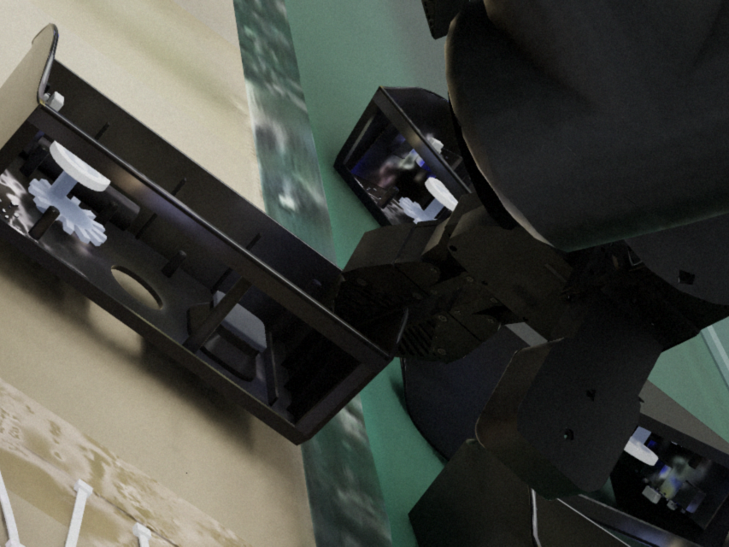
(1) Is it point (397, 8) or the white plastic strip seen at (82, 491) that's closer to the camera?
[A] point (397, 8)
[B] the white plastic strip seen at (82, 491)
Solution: B
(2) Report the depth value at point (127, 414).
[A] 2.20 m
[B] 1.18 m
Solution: B
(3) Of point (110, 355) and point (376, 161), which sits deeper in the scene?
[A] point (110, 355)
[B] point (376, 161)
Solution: B
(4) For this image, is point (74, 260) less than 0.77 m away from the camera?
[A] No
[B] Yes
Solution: A
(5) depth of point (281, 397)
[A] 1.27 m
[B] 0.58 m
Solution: A
